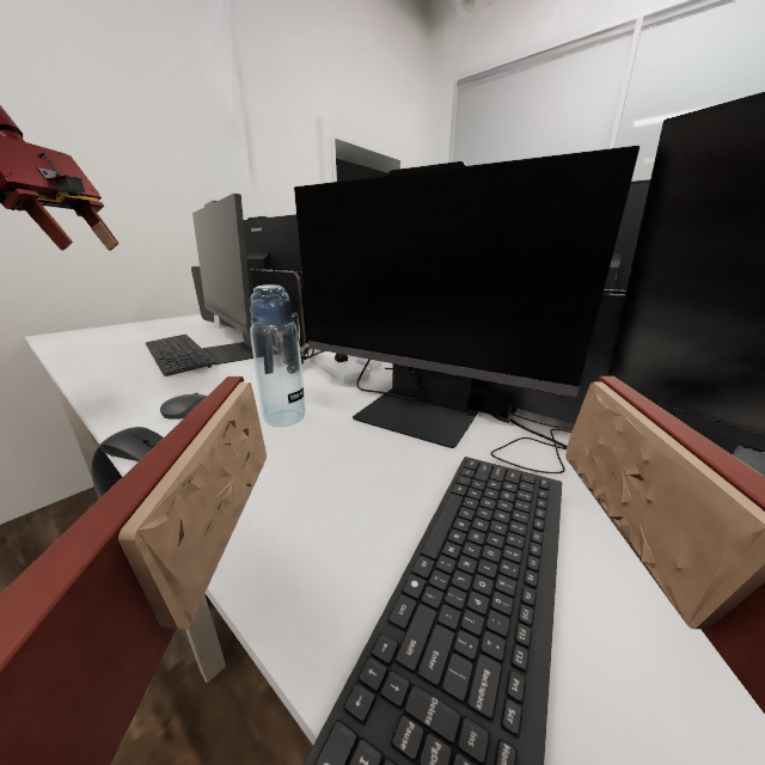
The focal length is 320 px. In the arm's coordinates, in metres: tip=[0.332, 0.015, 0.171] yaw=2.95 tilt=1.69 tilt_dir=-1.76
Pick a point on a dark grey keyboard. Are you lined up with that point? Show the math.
Dark grey keyboard: pixel (471, 631)
Spot straight below the gripper: below the image
Gap right in the image ≈ 0.068 m
Gap up in the image ≈ 0.109 m
Image right, in the arm's axes = (cos(yaw), sin(yaw)) = (cos(2.95), sin(2.95)) = (-0.982, 0.190)
Image up, in the arm's axes = (-sin(yaw), cos(yaw)) = (-0.190, -0.982)
Move = gap right × image right + gap up × image up = 0.068 × (-0.982, 0.190) + 0.109 × (-0.190, -0.982) = (-0.087, -0.094) m
Target = tip + move = (0.332, 0.015) + (-0.087, -0.094) = (0.245, -0.079) m
Distance to move = √((-0.087)² + (-0.094)²) = 0.128 m
Lined up (within 0.02 m)? 0.128 ≥ 0.02, so no
